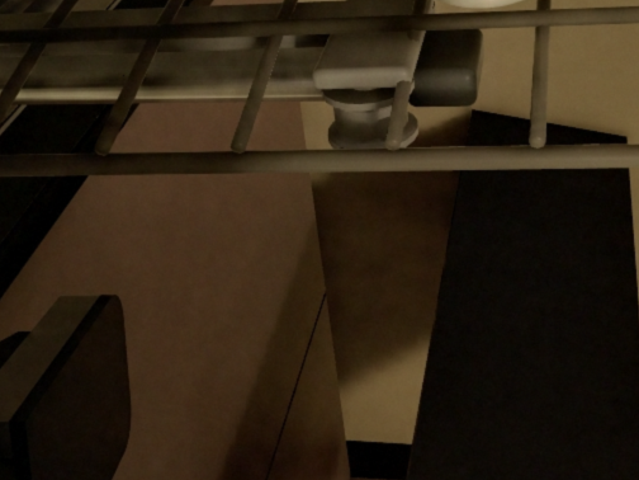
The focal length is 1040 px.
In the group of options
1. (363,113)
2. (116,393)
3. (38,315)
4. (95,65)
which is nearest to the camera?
(116,393)

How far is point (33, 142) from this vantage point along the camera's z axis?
483 mm

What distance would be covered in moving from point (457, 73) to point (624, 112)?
2.180 feet

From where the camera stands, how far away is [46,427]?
0.109m

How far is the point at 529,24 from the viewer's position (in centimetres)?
27.5

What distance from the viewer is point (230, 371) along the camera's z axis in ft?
2.342

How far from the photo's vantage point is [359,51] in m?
0.277

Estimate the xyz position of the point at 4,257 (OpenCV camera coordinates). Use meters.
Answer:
(-0.123, 0.007, 0.418)

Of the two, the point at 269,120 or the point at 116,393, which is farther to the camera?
the point at 269,120

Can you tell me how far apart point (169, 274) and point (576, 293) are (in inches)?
11.77

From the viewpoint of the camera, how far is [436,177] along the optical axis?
98.2 cm

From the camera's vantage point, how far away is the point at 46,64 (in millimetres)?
322

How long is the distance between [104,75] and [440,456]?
1.200 feet

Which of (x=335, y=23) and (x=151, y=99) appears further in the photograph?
(x=151, y=99)

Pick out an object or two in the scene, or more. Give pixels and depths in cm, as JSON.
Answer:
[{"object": "dishwasher rack", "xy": [375, 130], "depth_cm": 27.6}]

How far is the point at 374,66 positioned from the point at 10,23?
12.3 cm

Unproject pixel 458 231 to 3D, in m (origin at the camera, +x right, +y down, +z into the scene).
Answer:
(0.105, -0.006, 0.780)

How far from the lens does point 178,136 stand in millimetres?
606
